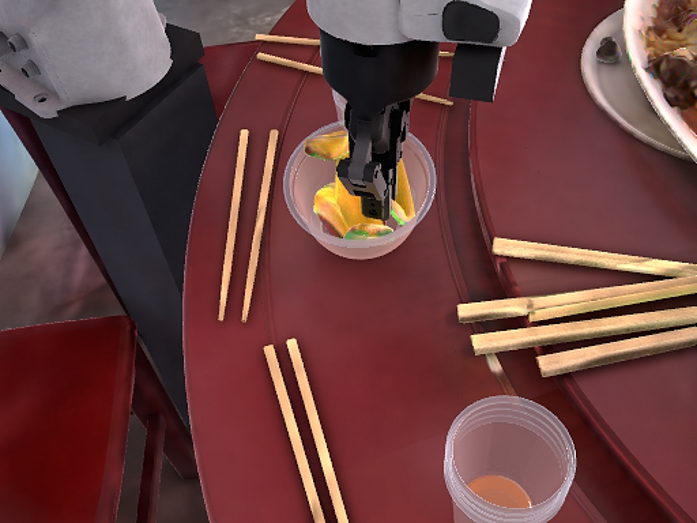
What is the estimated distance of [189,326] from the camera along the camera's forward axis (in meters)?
0.581

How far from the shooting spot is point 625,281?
1.762 ft

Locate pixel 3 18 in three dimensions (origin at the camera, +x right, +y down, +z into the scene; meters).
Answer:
(-0.332, -0.234, 0.706)

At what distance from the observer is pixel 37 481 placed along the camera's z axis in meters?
0.867

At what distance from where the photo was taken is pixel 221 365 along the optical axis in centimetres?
55.5

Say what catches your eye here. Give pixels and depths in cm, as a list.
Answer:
- white fish-shaped dish (630,18): 68.9 cm
- chopstick (266,172): 67.9 cm

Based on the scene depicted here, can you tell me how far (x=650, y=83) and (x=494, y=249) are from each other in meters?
0.221

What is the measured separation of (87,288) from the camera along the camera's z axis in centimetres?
159.0

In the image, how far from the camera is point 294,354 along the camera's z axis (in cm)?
55.0

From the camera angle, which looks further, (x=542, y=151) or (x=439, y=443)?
(x=542, y=151)

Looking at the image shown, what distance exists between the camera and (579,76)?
27.22 inches

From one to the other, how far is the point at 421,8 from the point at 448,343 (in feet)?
0.843

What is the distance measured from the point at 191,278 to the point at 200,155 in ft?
0.955

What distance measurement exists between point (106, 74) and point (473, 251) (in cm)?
39.7

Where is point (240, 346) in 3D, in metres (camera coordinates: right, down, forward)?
(-0.083, 0.066, 0.565)

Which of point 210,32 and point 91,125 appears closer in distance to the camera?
point 91,125

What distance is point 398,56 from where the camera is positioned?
0.427 meters

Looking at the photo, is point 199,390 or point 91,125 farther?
point 91,125
